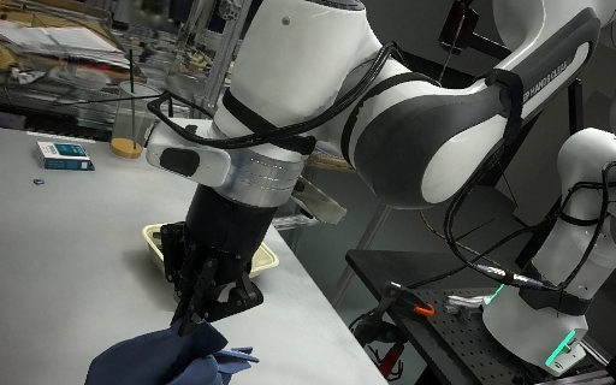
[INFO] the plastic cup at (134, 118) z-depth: 112 cm
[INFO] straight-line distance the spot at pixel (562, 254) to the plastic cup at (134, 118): 86 cm
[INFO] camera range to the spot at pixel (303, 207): 52 cm
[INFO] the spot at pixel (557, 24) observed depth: 45 cm
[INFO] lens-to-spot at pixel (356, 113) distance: 43 cm
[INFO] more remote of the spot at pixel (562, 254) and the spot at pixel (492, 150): The spot at pixel (562, 254)
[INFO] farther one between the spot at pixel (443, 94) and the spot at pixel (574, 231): The spot at pixel (574, 231)
